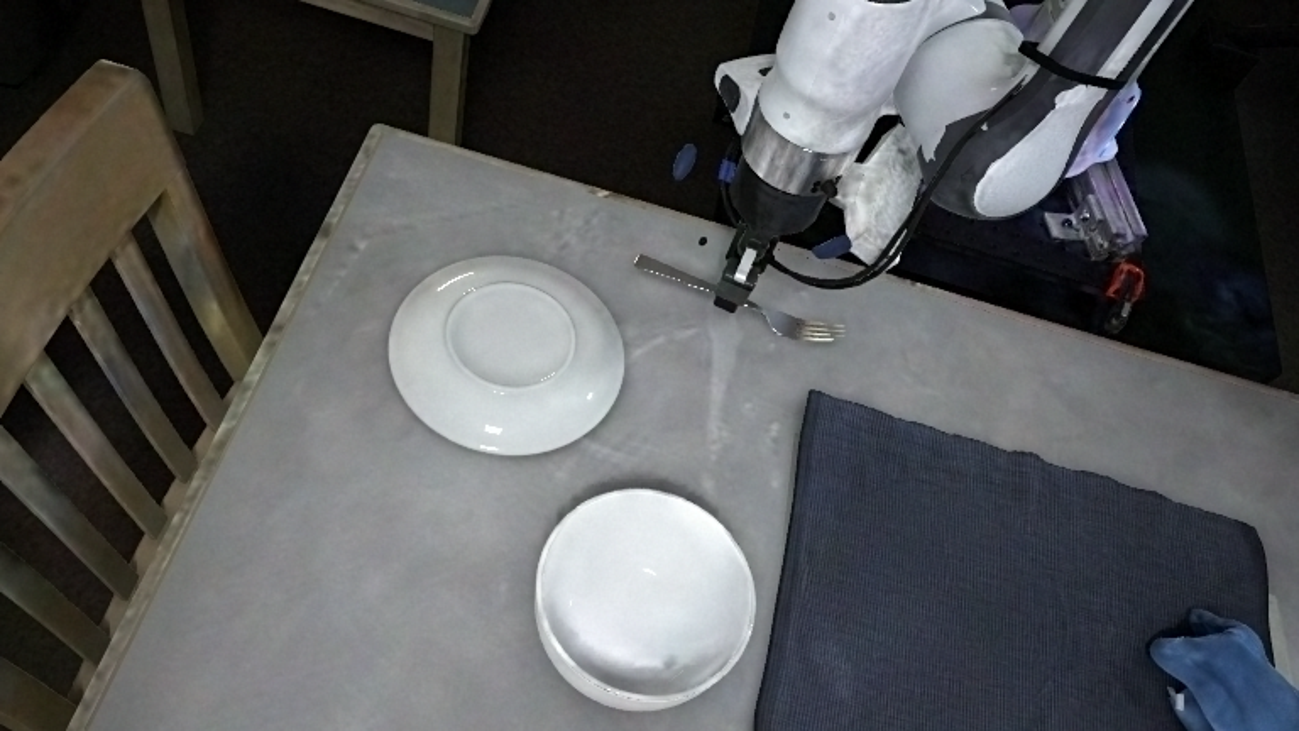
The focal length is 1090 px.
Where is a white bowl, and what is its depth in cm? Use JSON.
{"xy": [670, 621], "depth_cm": 81.2}
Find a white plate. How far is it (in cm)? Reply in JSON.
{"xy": [513, 390], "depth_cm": 86.9}
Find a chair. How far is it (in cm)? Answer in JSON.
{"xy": [120, 136], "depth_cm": 82.7}
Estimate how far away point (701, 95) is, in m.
2.250
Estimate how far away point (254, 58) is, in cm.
205.5
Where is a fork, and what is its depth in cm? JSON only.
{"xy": [785, 325], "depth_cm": 99.2}
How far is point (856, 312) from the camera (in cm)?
102.0
